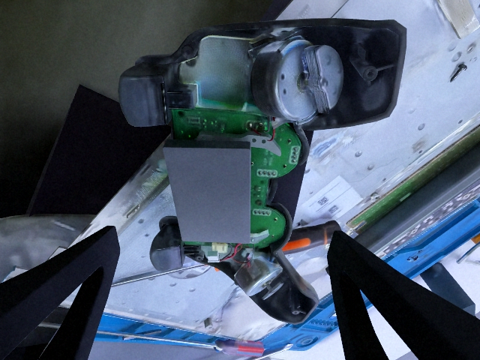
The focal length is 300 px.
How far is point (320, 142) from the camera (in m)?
0.171
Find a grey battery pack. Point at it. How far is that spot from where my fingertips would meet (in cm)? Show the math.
Where the fingertips would meet: pixel (225, 240), depth ≈ 11.7 cm
Grey battery pack: pixel (204, 194), depth ≈ 13.2 cm
Ahead = object depth - fingertip depth = 13.2 - 11.7 = 1.5 cm
Right of the fingertips ≈ -1.0 cm
Down from the fingertips ≈ -1.7 cm
Distance = √(ahead² + right² + down²) = √(1.5² + (-1.0)² + (-1.7)²) = 2.5 cm
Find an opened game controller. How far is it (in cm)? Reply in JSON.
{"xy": [316, 73], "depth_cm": 9.2}
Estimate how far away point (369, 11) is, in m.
0.131
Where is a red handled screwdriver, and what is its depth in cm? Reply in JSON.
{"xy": [226, 346], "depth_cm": 30.0}
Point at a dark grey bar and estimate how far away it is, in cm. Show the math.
Pixel: (407, 217)
Edge pixels: (416, 189), (434, 212)
Size in the image = √((434 - 416)² + (212 - 189)²) = 29 px
Physical size ≈ 2.0 cm
Depth = focal length × physical size / size in the image = 300 × 2.0 / 29 = 20.7 cm
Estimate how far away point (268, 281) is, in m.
0.165
